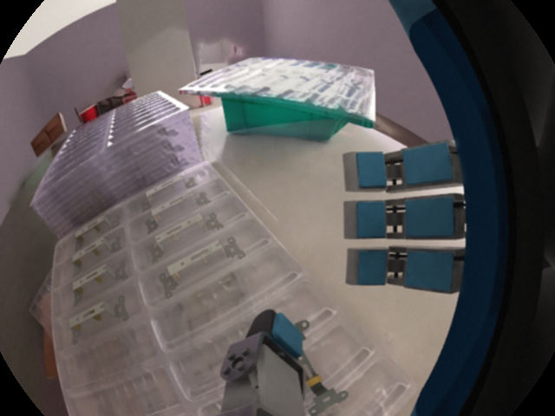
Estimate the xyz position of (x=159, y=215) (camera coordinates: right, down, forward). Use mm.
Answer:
(-173, 11, 286)

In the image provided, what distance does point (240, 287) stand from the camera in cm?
20.8

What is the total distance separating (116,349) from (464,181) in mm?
276

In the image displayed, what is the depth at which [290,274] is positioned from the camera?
21.7 centimetres

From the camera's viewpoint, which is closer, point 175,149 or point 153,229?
point 153,229

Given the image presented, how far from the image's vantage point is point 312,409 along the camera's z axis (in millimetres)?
109

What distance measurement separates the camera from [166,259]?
8.75 inches

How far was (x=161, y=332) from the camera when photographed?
0.169m

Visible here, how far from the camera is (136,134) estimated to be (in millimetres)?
298

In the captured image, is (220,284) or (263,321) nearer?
(263,321)

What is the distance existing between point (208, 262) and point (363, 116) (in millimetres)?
258

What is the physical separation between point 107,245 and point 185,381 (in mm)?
211

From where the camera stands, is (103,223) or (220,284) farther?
(103,223)

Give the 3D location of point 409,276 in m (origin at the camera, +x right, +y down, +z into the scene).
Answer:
(0.082, 0.042, 0.112)

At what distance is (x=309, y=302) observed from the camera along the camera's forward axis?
193 mm

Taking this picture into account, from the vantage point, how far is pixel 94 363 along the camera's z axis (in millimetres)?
130

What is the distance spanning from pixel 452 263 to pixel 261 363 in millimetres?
110
